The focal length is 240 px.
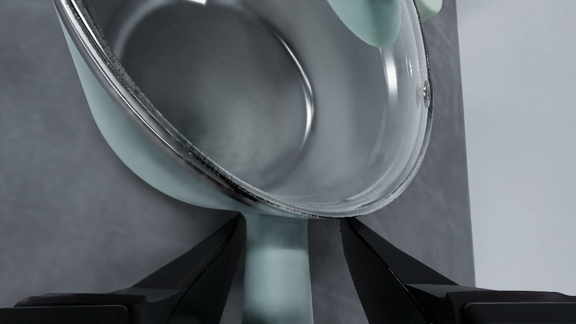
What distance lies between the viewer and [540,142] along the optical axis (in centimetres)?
34.9

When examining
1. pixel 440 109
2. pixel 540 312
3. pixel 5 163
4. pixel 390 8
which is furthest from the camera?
pixel 440 109

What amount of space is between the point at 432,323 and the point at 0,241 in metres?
0.154

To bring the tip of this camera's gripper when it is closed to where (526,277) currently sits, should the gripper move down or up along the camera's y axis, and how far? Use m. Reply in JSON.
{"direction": "down", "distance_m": 0.123}

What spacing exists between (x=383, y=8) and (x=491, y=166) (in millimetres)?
437

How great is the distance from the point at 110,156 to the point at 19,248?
49 mm

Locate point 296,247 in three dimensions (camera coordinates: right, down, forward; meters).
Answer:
(0.003, 0.034, 0.094)

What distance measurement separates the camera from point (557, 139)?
335 millimetres

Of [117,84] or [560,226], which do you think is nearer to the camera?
[117,84]

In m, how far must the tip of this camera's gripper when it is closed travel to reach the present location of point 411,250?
0.207

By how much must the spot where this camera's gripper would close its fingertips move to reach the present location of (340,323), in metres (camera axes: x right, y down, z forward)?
(0.040, 0.098, 0.066)

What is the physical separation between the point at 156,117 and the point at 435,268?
13.73 inches

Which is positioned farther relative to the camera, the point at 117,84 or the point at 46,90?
the point at 46,90

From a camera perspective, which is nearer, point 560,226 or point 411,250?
point 411,250

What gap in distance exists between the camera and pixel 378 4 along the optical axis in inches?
2.82

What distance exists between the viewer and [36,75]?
0.109 m

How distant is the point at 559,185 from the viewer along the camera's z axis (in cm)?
32.1

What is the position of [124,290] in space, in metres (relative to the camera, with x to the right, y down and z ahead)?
(-0.046, 0.036, 0.067)

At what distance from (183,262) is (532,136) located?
491 mm

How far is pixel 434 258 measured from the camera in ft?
0.969

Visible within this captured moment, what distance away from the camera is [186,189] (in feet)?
0.279

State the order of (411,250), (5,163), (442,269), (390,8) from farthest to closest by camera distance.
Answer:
(442,269) → (411,250) → (5,163) → (390,8)

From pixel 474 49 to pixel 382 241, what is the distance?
0.549m

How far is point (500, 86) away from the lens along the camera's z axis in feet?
1.340

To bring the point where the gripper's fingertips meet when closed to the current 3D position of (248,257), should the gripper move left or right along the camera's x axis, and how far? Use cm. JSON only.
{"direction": "left", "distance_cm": 1.8}

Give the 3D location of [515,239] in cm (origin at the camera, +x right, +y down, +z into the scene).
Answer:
(32.4, 11.1, 34.1)

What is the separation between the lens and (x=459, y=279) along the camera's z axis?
32.6cm
